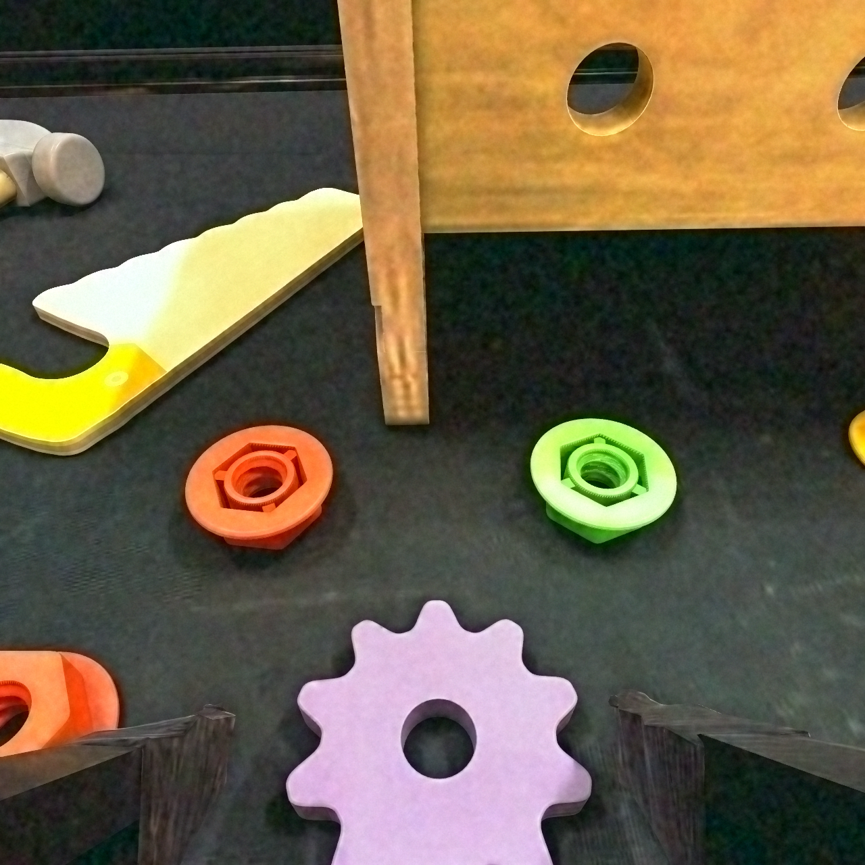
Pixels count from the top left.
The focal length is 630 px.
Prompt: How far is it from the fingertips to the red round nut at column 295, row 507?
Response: Approximately 5 centimetres

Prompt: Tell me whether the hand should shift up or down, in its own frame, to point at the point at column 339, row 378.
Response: Up

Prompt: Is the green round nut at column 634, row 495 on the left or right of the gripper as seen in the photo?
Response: Right

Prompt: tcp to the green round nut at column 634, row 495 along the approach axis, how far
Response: Approximately 4 centimetres

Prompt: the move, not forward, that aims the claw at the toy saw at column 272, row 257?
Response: Left by 6 centimetres, then up by 10 centimetres

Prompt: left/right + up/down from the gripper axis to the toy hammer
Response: Left by 15 centimetres, then up by 14 centimetres

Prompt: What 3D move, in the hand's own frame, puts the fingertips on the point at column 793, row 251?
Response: Right by 14 centimetres, then up by 11 centimetres, then forward by 14 centimetres

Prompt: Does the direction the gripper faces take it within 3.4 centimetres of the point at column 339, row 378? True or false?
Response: False

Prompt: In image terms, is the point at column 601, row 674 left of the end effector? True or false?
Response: False

